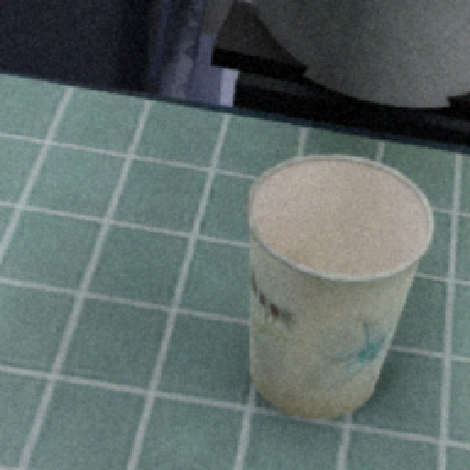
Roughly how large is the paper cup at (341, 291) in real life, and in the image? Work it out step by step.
Real size ≈ 10.1 cm
Edge pixels: (336, 154), (347, 413)
Size in the image = √((347 - 336)² + (413 - 154)²) = 259 px
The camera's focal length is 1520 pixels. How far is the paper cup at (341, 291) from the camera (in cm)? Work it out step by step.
Depth = focal length × real size / size in the image = 1520 × 10.1 / 259 = 59.3 cm
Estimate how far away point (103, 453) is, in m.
0.563
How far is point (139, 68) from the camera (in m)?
0.918
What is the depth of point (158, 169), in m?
0.698
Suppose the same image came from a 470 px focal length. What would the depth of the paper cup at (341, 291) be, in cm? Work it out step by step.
Depth = focal length × real size / size in the image = 470 × 10.1 / 259 = 18.3 cm
